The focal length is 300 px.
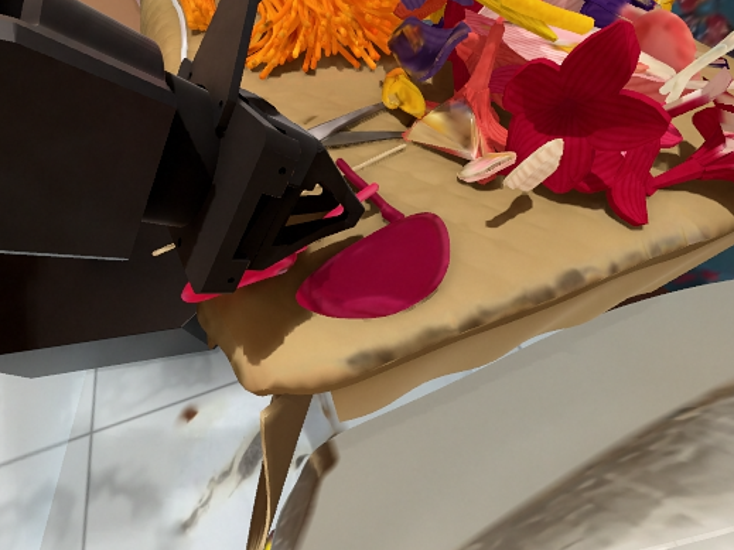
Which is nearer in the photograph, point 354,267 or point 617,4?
point 354,267

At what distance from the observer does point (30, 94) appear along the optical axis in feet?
0.185

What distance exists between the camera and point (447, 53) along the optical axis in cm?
21.5

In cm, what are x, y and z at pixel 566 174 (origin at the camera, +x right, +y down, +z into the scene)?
(14.1, -7.5, 22.4)

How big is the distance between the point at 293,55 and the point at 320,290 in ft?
0.845

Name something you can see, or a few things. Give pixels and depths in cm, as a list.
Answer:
- artificial flowers (580,28): 20.8 cm
- magenta petal (396,269): 19.6 cm

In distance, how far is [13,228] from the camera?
0.228 feet

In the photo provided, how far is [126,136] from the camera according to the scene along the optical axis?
0.235 feet

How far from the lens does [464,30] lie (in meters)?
0.196

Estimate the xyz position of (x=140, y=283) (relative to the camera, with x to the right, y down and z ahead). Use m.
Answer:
(-0.564, 0.016, 0.710)

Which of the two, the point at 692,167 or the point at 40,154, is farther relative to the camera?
the point at 692,167

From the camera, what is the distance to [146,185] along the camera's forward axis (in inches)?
3.23

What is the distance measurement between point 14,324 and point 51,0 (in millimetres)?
946

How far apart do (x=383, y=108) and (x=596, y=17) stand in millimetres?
172

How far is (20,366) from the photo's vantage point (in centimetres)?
69.5

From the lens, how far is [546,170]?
7.81 inches

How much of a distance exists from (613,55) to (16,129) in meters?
0.259

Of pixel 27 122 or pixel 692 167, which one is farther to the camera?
pixel 692 167
